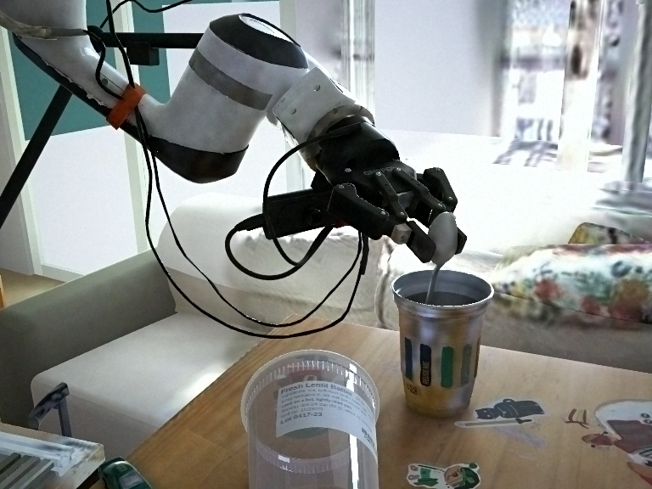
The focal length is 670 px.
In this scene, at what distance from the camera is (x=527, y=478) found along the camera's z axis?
56.6 cm

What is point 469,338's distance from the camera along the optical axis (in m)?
0.626

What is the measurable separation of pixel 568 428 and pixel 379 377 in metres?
0.197

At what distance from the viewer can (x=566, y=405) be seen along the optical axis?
671 mm

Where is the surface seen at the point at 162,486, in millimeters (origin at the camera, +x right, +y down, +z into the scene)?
(-137, 202, 565)

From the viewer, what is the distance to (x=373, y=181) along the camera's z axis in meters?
0.653

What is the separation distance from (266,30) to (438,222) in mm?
271

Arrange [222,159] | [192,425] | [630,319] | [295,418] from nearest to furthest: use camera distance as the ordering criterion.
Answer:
[295,418]
[192,425]
[222,159]
[630,319]

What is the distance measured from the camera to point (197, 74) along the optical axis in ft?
2.223

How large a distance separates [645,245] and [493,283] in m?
0.384

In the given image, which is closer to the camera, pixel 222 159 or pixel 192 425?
pixel 192 425

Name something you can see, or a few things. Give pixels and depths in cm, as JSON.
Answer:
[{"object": "silver cup", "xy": [432, 387], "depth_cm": 64.0}, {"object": "silver spoon", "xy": [446, 247], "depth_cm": 60.9}, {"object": "flowered pillow", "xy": [541, 266], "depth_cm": 175.2}]

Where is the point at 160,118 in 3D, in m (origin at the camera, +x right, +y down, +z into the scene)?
(-0.172, -0.132, 0.704)

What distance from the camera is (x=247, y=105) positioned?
0.686 metres

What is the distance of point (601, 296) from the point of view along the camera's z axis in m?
1.634

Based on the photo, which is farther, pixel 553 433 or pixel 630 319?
pixel 630 319

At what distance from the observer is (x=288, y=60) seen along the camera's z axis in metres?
0.690

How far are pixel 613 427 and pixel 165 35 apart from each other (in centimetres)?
88.5
